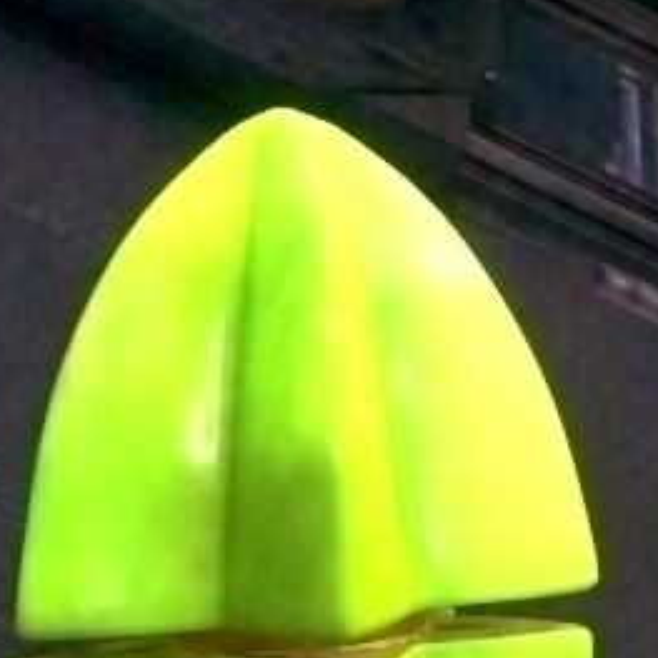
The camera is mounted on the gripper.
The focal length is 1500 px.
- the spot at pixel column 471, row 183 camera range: 18.0 in
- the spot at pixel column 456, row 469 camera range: 5.1 in
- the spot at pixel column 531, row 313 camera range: 16.5 in
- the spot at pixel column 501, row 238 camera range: 17.5 in
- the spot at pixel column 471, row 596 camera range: 5.0 in
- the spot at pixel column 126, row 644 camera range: 5.4 in
